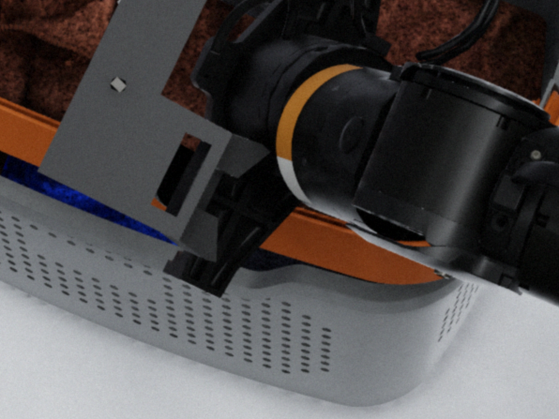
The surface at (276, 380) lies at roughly 1.29 m from the camera.
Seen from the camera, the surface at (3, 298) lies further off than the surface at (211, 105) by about 0.35 m.
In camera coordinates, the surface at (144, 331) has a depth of 1.29 m.
